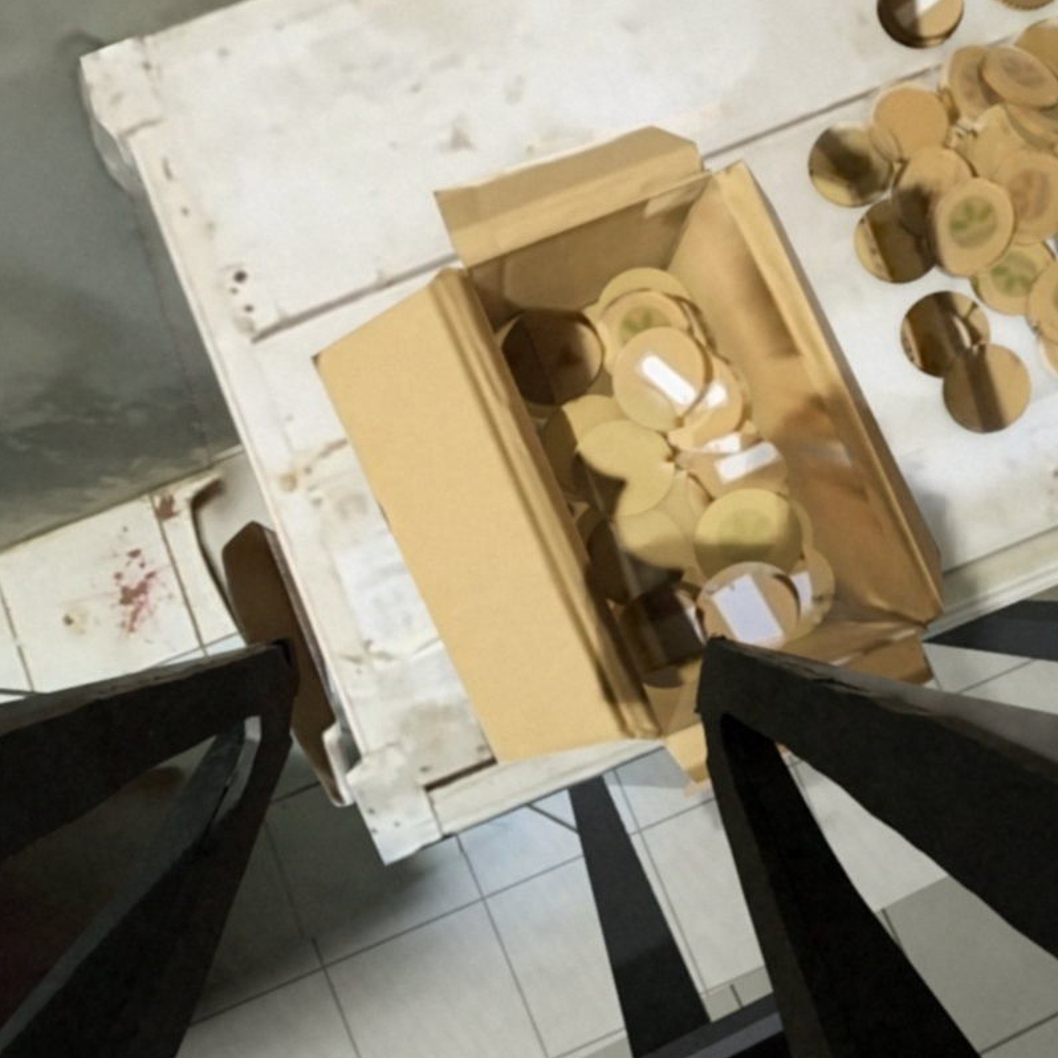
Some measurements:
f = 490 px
1. need width of the shiny golden-brown disk near column 972, row 378
Reply in plain English.
The shiny golden-brown disk near column 972, row 378: about 5.7cm.
2. check: width of the glossy golden-tan disk near column 672, row 386 < 3.3cm?
No.
3. Where along the depth axis is the shiny golden-brown disk near column 972, row 378, counting from the camera? Reply in plain English.
Roughly 30.2cm.
